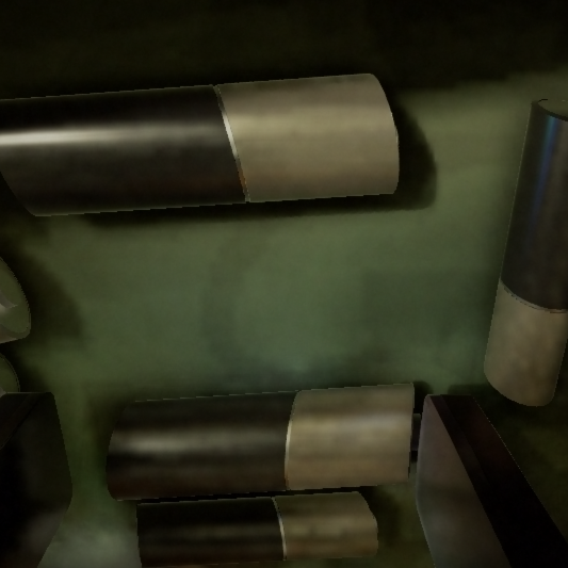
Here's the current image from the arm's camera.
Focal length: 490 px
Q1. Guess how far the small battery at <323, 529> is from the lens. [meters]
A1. Depth: 0.084 meters.

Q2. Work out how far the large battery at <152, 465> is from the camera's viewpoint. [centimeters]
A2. I'd estimate 7.5 centimeters.

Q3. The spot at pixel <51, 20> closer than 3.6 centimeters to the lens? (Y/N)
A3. N.

